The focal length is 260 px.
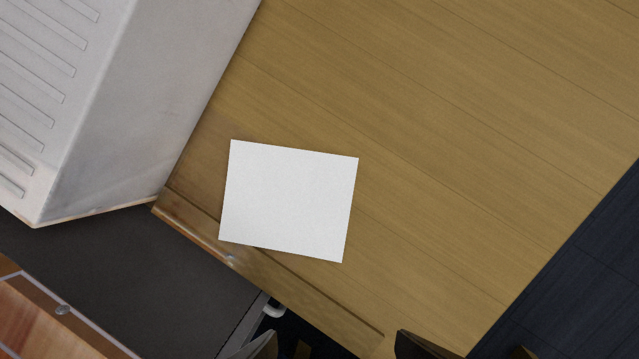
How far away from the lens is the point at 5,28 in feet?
0.566

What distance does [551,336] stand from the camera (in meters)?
0.683

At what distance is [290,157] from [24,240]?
0.219 metres

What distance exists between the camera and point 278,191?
0.281 metres

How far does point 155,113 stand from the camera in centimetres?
22.7

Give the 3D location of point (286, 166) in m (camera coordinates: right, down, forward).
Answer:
(-0.036, -0.014, 0.278)

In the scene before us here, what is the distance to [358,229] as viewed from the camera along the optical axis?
276mm

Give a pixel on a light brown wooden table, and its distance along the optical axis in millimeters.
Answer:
[349,325], 282 millimeters

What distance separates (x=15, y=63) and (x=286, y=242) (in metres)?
0.250

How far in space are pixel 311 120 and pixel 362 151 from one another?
0.062 metres

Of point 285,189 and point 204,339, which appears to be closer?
point 204,339

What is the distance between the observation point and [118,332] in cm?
17.5

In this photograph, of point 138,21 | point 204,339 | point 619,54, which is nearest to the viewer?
point 138,21

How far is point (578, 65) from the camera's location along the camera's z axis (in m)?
0.233

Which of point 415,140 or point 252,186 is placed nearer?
point 415,140

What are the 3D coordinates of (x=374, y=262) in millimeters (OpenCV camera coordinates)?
(59, 89, 278)

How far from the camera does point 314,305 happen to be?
11.25 inches

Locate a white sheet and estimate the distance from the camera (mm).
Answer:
(304,190), 278 mm

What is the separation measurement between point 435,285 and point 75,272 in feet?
1.043
